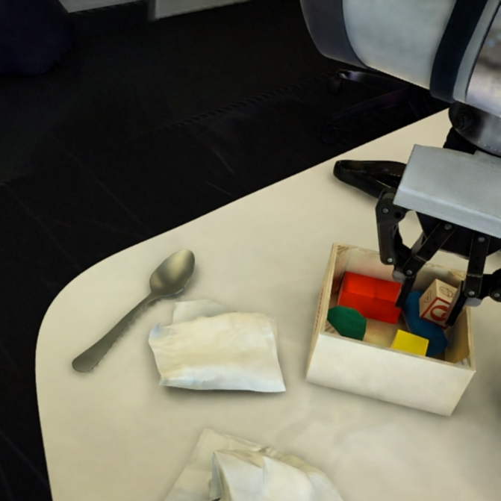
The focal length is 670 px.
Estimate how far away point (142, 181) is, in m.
2.12
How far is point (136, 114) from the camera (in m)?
2.42
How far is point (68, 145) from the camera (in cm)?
222.9
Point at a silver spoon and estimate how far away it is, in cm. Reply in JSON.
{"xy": [178, 278], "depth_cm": 68.5}
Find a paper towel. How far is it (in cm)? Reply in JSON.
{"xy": [225, 350], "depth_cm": 60.2}
